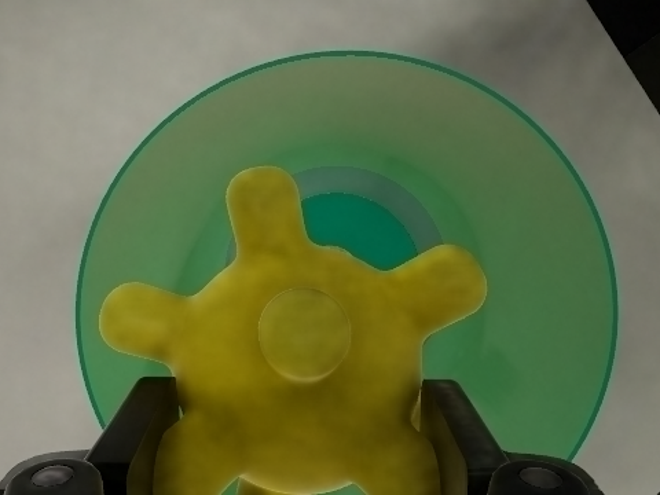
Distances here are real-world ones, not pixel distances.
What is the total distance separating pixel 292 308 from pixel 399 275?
0.119 feet

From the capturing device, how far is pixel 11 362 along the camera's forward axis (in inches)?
11.03

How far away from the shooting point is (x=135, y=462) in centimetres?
9.8

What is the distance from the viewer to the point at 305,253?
12.9 cm

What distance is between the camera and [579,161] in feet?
0.898

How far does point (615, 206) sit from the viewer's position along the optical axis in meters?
0.276

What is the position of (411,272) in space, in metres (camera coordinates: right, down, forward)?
(0.015, 0.005, 0.131)

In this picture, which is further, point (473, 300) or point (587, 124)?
point (587, 124)

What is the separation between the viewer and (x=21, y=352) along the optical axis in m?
0.280

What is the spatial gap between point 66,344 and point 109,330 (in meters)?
0.166

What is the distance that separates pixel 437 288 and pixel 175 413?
0.177 feet

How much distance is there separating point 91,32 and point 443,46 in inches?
5.37

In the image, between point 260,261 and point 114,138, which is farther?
point 114,138

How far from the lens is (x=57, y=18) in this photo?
263 millimetres

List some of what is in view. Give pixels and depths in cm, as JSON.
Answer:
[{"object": "yellow spiky toy", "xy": [310, 322], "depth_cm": 10.0}]

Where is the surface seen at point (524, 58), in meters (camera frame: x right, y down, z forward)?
(0.075, -0.073, 0.268)

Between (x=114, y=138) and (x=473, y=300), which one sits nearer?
(x=473, y=300)

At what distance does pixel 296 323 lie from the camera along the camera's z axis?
10.0 centimetres
